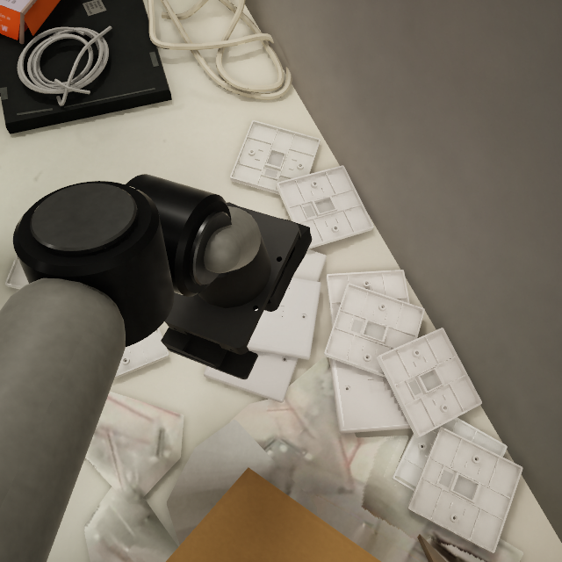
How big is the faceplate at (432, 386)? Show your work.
Physical size ≈ 8.9 cm
Opposite edges: (409, 341), (449, 420)
Size in pixels = √((449 - 409)² + (420 - 341)²) = 89 px
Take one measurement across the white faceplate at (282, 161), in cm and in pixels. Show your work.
Physical size ≈ 8.9 cm
Opposite edges: (240, 149), (310, 169)
Size in pixels = √((310 - 240)² + (169 - 149)²) = 73 px
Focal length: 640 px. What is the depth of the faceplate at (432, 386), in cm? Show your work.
Distance = focal length · physical size / size in pixels = 640 · 8.9 / 89 = 64.0 cm
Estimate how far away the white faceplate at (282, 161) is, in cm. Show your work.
Distance = focal length · physical size / size in pixels = 640 · 8.9 / 73 = 78.0 cm
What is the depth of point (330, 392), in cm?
67.5
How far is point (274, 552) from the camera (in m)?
0.478
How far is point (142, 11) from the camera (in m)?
0.849
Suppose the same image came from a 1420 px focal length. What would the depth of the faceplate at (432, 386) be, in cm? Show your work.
Distance = focal length · physical size / size in pixels = 1420 · 8.9 / 89 = 142.0 cm
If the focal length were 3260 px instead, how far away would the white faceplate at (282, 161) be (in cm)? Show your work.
Distance = focal length · physical size / size in pixels = 3260 · 8.9 / 73 = 397.5 cm
